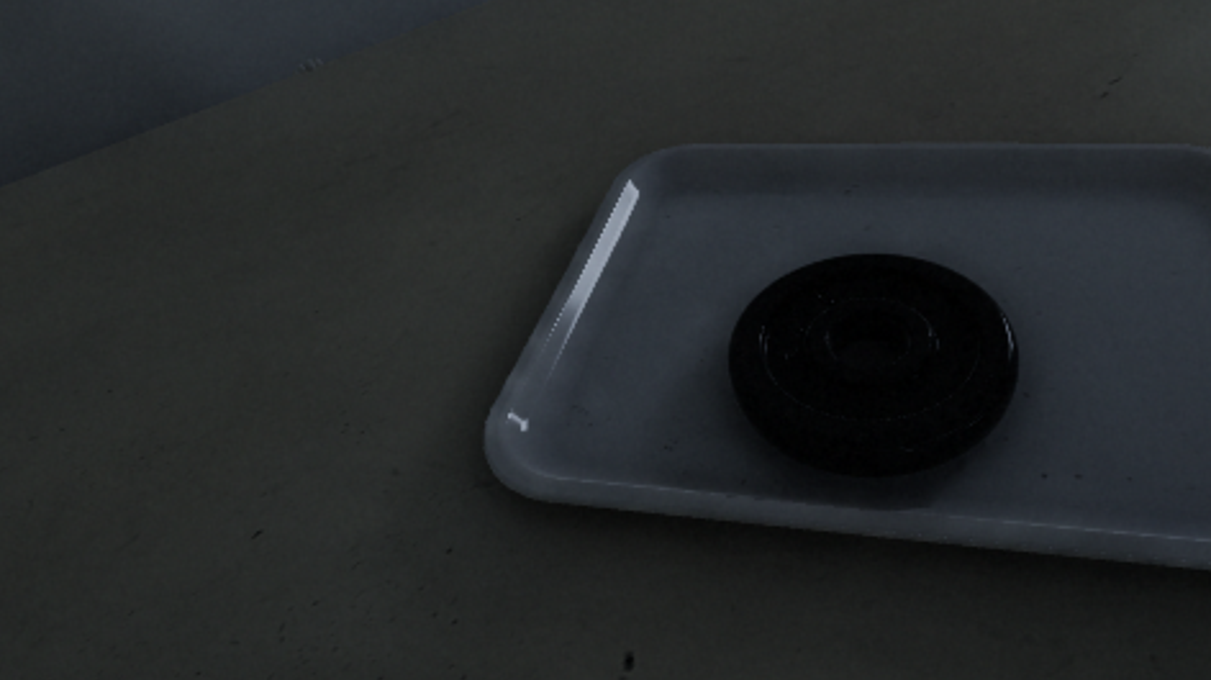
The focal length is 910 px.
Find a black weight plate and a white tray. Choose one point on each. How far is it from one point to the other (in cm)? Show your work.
Black weight plate: at (886, 291), depth ≈ 31.9 cm
White tray: at (1178, 345), depth ≈ 29.8 cm
Difference across the image ≈ 9.3 cm
Depth difference = 31.9 - 29.8 = 2.1 cm
Distance = sqrt(difference across the image^2 + depth difference^2) = sqrt(9.3^2 + 2.1^2) = 9.5 cm
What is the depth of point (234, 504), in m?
0.30
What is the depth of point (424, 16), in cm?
61.7
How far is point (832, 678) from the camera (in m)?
0.23
